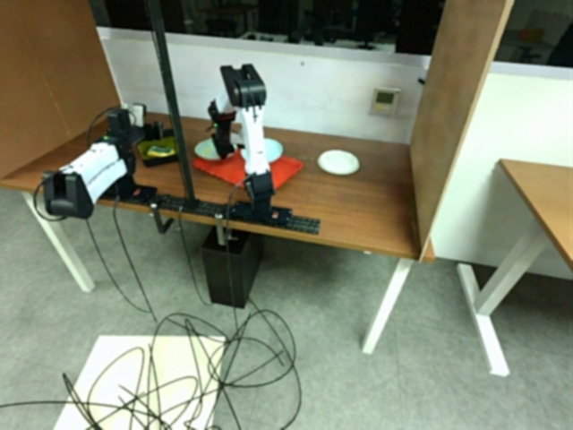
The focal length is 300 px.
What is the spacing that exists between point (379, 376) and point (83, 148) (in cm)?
170.4

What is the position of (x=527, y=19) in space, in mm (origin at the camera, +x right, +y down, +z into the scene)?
(957, -776, 1205)

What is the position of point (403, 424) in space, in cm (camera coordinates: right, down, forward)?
(47.6, 85.2, 123.8)

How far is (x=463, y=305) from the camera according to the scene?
169.1 centimetres

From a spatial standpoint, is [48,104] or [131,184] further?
[48,104]

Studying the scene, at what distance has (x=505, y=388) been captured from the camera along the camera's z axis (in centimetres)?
136.2

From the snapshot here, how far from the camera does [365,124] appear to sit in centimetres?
154.4

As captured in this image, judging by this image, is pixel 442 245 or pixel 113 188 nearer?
pixel 113 188

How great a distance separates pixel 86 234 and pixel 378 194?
1880 millimetres

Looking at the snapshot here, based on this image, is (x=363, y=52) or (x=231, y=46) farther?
(x=231, y=46)

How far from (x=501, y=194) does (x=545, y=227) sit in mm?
578

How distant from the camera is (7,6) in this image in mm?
1109

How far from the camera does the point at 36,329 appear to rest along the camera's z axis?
148.8cm

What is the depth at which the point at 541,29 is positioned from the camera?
1.215 meters

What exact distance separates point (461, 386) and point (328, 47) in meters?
1.650

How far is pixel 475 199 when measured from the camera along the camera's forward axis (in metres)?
1.672

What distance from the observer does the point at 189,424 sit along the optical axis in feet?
3.844

